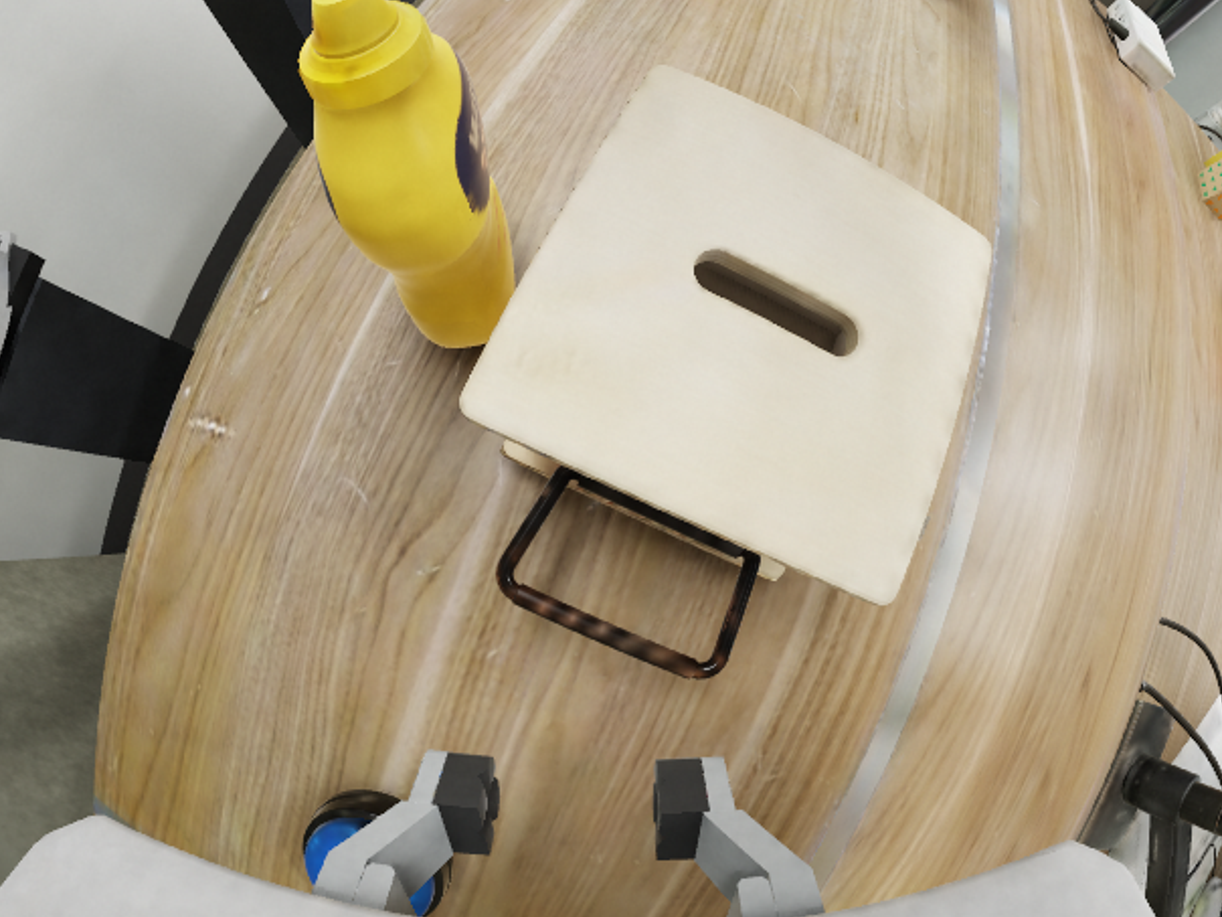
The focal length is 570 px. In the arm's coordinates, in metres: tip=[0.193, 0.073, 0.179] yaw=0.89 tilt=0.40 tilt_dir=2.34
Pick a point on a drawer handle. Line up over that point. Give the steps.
Drawer handle: at (597, 632)
Where the gripper would land: (578, 630)
Offset right in the picture ≈ 0.008 m
Offset up in the picture ≈ 0.013 m
Picture right, in the arm's axes = (cos(yaw), sin(yaw)) = (cos(0.89), sin(0.89)) = (0.629, 0.777)
Picture up, in the arm's axes = (-sin(yaw), cos(yaw)) = (-0.777, 0.629)
Move = offset right × picture right + offset up × picture up = 0.008 × (0.629, 0.777) + 0.013 × (-0.777, 0.629) = (-0.005, 0.014) m
Goal = tip + move = (0.193, 0.073) + (-0.005, 0.014) = (0.188, 0.087) m
Length of the move = √((-0.005)² + 0.014²) = 0.015 m
Lined up before the move (within 0.02 m)? 0.015 < 0.02, so yes
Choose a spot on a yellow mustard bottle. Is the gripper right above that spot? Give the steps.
Yellow mustard bottle: at (381, 164)
Where the gripper would land: (578, 630)
Offset right in the picture ≈ -0.059 m
Offset up in the picture ≈ 0.159 m
Picture right, in the arm's axes = (cos(yaw), sin(yaw)) = (cos(0.89), sin(0.89)) = (0.629, 0.777)
Picture up, in the arm's axes = (-sin(yaw), cos(yaw)) = (-0.777, 0.629)
Move = offset right × picture right + offset up × picture up = -0.059 × (0.629, 0.777) + 0.159 × (-0.777, 0.629) = (-0.161, 0.054) m
Goal = tip + move = (0.193, 0.073) + (-0.161, 0.054) = (0.032, 0.127) m
Length of the move = √((-0.161)² + 0.054²) = 0.170 m
Lined up (within 0.02 m)? 0.170 ≥ 0.02, so no
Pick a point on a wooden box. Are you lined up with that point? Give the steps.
Wooden box: at (858, 446)
Where the gripper would land: (578, 630)
Offset right in the picture ≈ 0.088 m
Offset up in the picture ≈ 0.079 m
Picture right, in the arm's axes = (cos(yaw), sin(yaw)) = (cos(0.89), sin(0.89)) = (0.629, 0.777)
Picture up, in the arm's axes = (-sin(yaw), cos(yaw)) = (-0.777, 0.629)
Move = offset right × picture right + offset up × picture up = 0.088 × (0.629, 0.777) + 0.079 × (-0.777, 0.629) = (-0.006, 0.118) m
Goal = tip + move = (0.193, 0.073) + (-0.006, 0.118) = (0.187, 0.191) m
Length of the move = √((-0.006)² + 0.118²) = 0.118 m
Lined up (within 0.02 m)? 0.118 ≥ 0.02, so no
